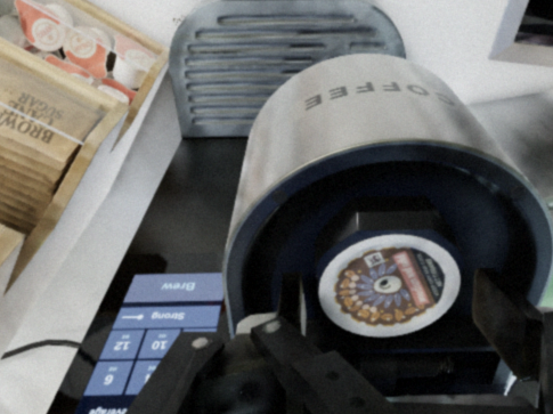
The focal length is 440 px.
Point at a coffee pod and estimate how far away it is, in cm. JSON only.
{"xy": [424, 279], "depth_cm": 15.7}
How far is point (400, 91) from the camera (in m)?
0.160
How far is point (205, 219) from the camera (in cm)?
29.8
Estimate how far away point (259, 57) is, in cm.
36.1
